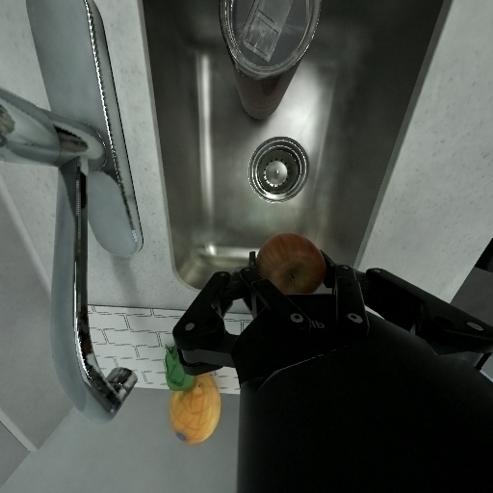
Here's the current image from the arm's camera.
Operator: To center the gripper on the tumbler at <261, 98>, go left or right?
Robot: Left.
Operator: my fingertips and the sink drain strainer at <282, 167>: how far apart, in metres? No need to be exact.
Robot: Roughly 0.25 metres.
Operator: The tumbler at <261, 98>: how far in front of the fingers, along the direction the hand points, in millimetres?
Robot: Roughly 102 millimetres.
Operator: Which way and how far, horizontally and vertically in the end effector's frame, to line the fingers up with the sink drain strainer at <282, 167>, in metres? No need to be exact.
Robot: Right 0.03 metres and up 0.11 metres.
